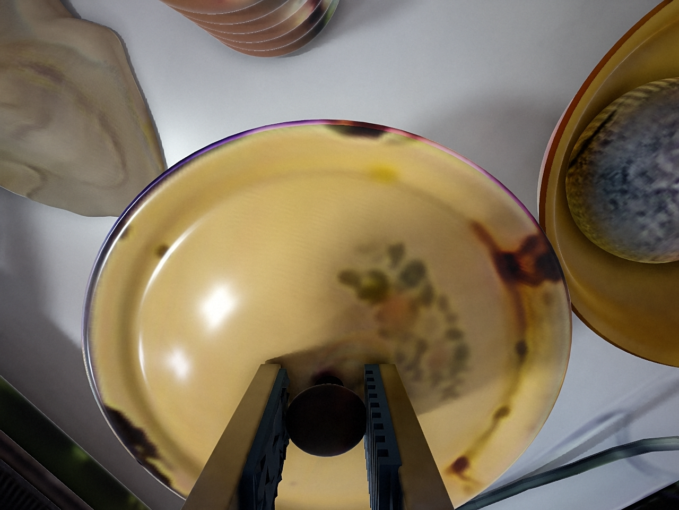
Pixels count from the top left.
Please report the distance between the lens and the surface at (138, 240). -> Looks like 0.10 meters.
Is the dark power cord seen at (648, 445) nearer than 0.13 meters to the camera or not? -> No.
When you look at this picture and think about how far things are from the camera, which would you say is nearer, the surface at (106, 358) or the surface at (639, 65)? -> The nearer one is the surface at (106, 358).
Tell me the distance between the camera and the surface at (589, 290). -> About 0.17 meters from the camera.
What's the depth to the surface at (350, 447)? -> It's 0.10 meters away.
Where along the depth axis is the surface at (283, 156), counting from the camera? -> It's about 0.10 meters away.
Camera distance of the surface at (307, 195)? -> It's roughly 0.10 meters from the lens.
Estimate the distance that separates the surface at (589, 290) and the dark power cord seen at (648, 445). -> I'd say 0.10 meters.
